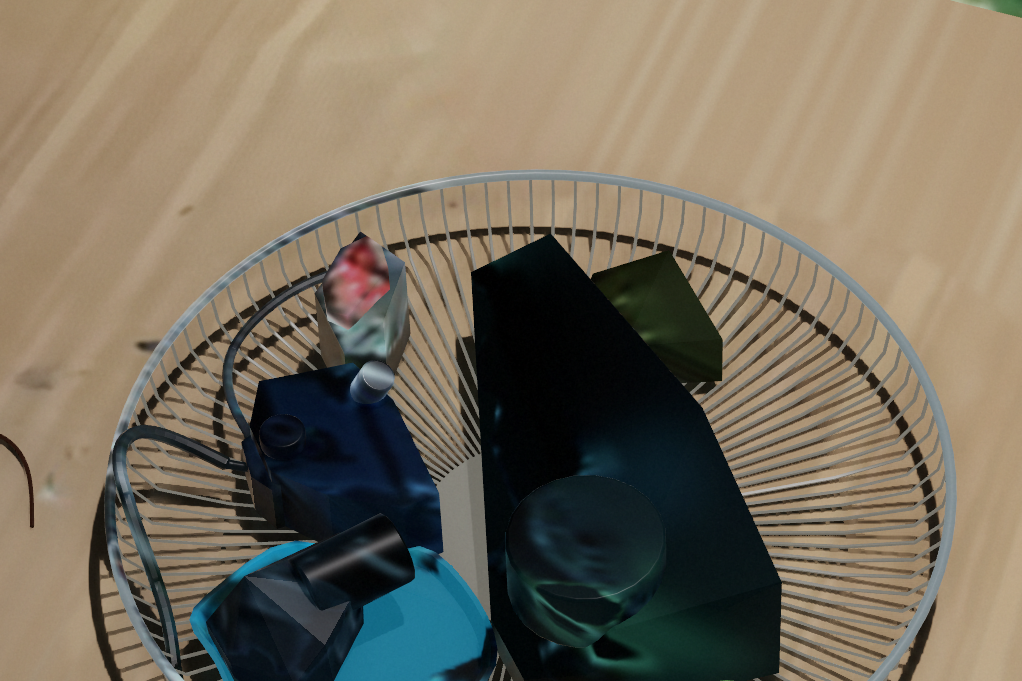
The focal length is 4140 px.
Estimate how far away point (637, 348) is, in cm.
160.7
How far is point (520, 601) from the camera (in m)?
1.536
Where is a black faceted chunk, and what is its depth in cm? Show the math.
Position in the image: (309, 611)
Opposite edges: (269, 564), (355, 636)
Size in the image = √((355 - 269)² + (636 - 564)²) = 112 px
Real size ≈ 4.4 cm
Distance = focal length · real size / size in the image = 4140 · 4.4 / 112 = 162.6 cm
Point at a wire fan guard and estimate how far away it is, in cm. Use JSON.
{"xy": [207, 295], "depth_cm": 165.5}
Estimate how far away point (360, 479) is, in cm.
159.0
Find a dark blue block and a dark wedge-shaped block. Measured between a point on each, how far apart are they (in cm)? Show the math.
Dark blue block: at (361, 464), depth ≈ 159.4 cm
Dark wedge-shaped block: at (619, 544), depth ≈ 153.1 cm
Difference across the image ≈ 10.4 cm
Depth difference = 159.4 - 153.1 = 6.3 cm
Straight-line distance = √(difference across the image² + depth difference²) = √(10.4² + 6.3²) = 12.2 cm
